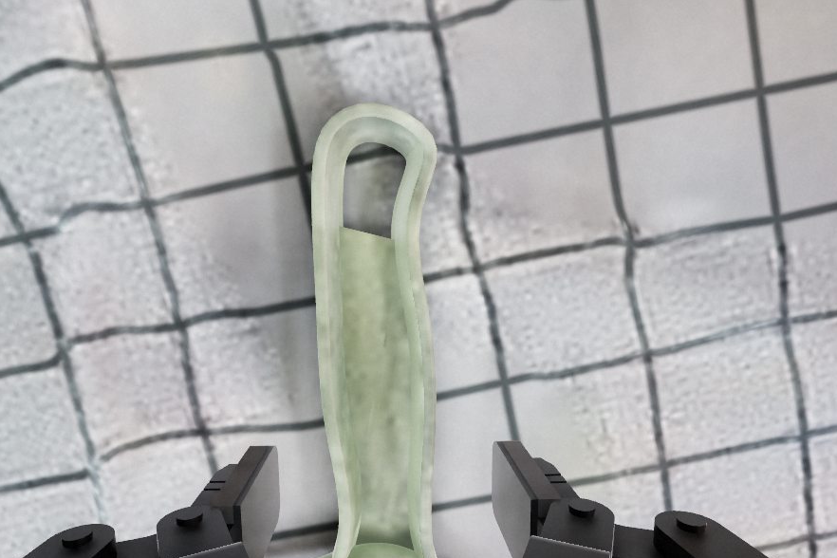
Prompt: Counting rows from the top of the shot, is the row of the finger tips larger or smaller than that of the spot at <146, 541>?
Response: Smaller

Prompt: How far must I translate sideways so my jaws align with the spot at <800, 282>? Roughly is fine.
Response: 13 cm right

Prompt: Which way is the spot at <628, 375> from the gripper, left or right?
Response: Right

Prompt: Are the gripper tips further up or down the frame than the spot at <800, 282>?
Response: Down

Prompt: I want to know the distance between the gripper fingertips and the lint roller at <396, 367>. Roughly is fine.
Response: About 3 cm

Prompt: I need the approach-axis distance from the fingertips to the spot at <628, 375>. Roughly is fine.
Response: About 3 cm

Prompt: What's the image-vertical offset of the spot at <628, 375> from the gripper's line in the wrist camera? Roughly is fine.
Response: 2 cm up

